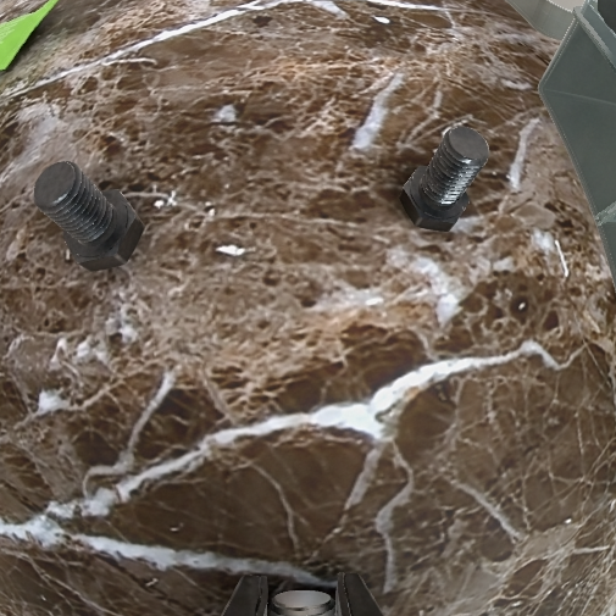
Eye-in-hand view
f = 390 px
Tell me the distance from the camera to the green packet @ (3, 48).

12.1 cm, roughly.

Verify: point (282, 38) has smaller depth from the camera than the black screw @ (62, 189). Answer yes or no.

No.

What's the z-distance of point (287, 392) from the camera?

The depth is 9.8 cm.

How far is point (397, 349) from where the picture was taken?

Depth: 10.1 cm.

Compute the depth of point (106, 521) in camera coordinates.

Roughly 8.7 cm from the viewpoint.

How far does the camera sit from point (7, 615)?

It's roughly 7.5 cm from the lens.

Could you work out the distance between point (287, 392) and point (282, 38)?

13.0 cm

